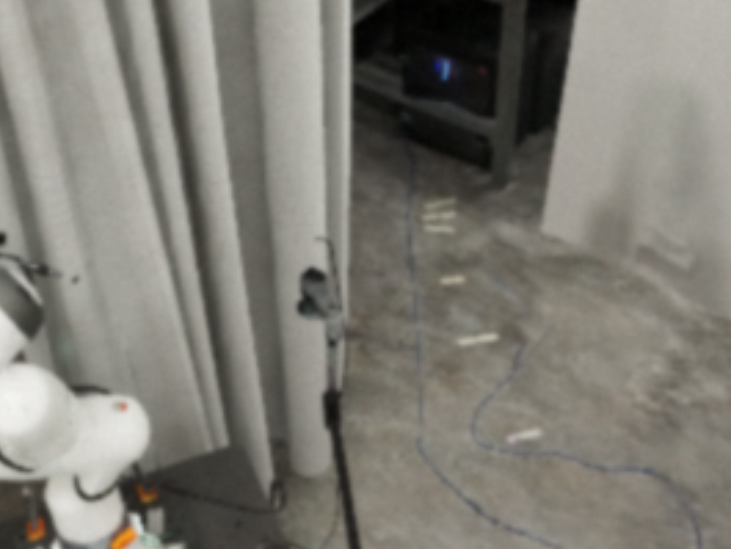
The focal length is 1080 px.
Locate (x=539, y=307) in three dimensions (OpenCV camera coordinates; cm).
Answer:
(53.8, 10.7, 342.2)

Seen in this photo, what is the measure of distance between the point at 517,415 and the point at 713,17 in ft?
3.847

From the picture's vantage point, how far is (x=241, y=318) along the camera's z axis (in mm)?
2298

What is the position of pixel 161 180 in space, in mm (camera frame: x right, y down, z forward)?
(-378, -172, 1980)

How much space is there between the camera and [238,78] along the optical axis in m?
2.208

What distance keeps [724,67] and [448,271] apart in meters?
1.044

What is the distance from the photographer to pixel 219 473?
196.8cm

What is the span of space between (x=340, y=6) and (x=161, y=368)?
0.810 meters

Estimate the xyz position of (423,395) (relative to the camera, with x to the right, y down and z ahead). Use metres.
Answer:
(0.166, 0.357, 3.156)

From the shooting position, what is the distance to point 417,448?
9.870ft

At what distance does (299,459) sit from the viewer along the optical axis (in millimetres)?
2861

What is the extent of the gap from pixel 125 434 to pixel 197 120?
2.219 ft

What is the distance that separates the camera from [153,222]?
195.2cm

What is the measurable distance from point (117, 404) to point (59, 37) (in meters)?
0.631

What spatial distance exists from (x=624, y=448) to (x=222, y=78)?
61.57 inches

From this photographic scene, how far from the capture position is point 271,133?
215.8 centimetres

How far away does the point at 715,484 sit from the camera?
2920mm

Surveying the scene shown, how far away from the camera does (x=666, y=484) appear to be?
2.920 meters
